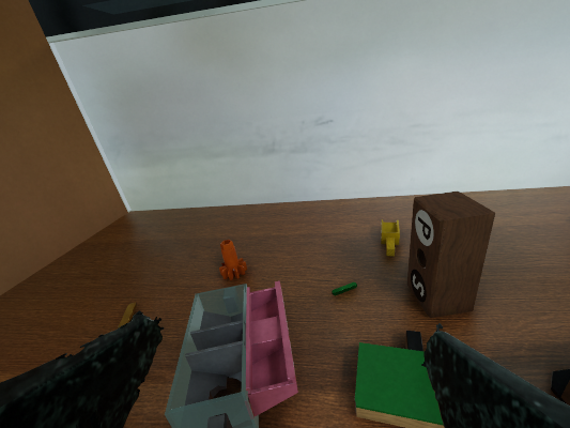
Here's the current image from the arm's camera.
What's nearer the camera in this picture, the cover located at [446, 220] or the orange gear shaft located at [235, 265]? The cover, by the look of it.
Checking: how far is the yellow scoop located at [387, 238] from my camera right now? Roughly 42.3 centimeters from the viewpoint.
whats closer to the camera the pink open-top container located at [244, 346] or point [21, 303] Going with the pink open-top container located at [244, 346].
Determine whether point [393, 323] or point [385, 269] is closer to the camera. Point [393, 323], I think.
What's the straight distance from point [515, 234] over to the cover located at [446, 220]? They're about 27.2 centimeters apart.
